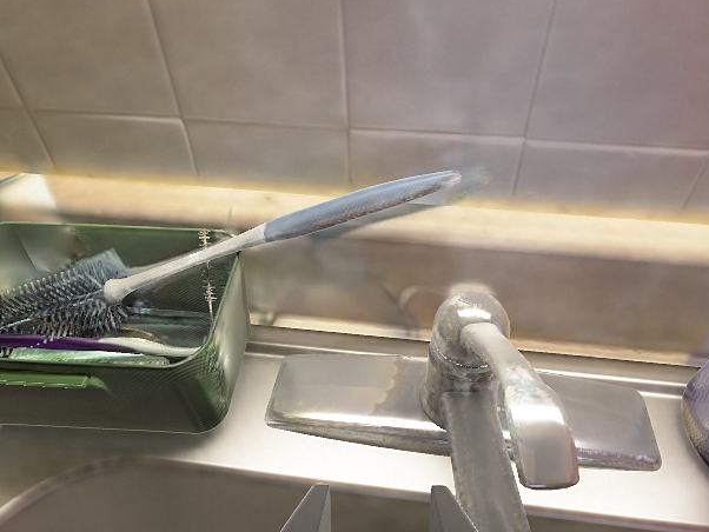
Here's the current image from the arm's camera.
fingers to the sink faucet near (x=455, y=327) forward along the approach axis = 16 centimeters.
forward reach from the gripper tips to the point at (x=678, y=429) = 19 centimeters.
distance, fingertips to the purple toothbrush = 30 centimeters.
TCP lateral offset to the sink faucet near (x=455, y=327) = Right 4 centimeters.
closest to claw, the blue long handled brush near (x=66, y=316) or the point at (x=154, y=425) = The point at (x=154, y=425).
the point at (x=243, y=391) distance from lens = 35 centimeters.
